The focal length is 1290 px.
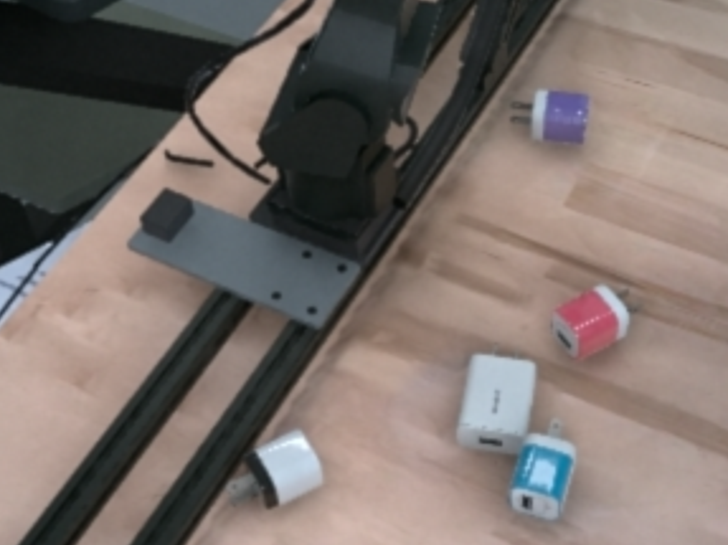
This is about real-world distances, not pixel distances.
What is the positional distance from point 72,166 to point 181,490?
2.502 feet

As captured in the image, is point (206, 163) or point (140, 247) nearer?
point (140, 247)

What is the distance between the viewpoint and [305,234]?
31.65 inches

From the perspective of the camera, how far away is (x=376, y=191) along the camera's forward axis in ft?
2.512

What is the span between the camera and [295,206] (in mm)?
793

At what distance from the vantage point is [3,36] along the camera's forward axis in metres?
1.102

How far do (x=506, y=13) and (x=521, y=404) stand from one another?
0.285 meters

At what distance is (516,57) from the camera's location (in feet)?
3.038

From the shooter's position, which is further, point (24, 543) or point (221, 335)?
point (221, 335)

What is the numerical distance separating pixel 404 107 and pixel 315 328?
0.492 feet

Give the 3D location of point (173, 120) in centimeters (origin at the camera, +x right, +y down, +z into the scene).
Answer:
(-21.3, -17.0, 143.3)

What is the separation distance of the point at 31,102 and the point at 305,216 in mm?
776

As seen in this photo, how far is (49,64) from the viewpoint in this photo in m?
1.076

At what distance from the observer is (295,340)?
77.0 centimetres

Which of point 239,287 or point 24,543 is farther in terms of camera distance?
point 239,287

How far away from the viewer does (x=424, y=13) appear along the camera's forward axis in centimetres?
69.7

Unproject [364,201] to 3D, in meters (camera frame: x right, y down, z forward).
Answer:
(0.000, -0.042, 0.771)

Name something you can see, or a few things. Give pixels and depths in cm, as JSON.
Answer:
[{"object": "white charger cube", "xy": [500, 409], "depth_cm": 72.4}]
